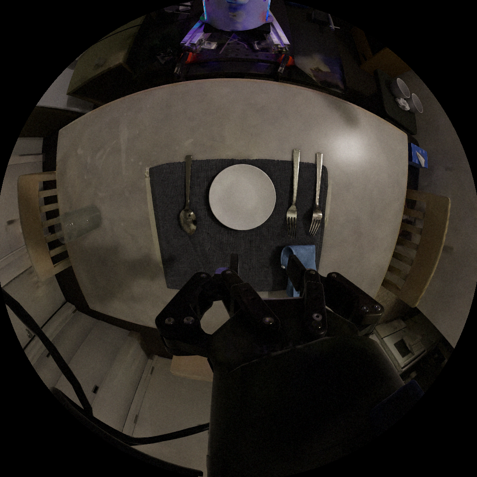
Operator: Compared to 6 cm, is the white plate at (244, 190) wider?
A. Yes B. No
Robot: A
Operator: What's the distance to the glass container at (74, 220) from the camera position?
A. 25.9 cm B. 55.4 cm
Robot: A
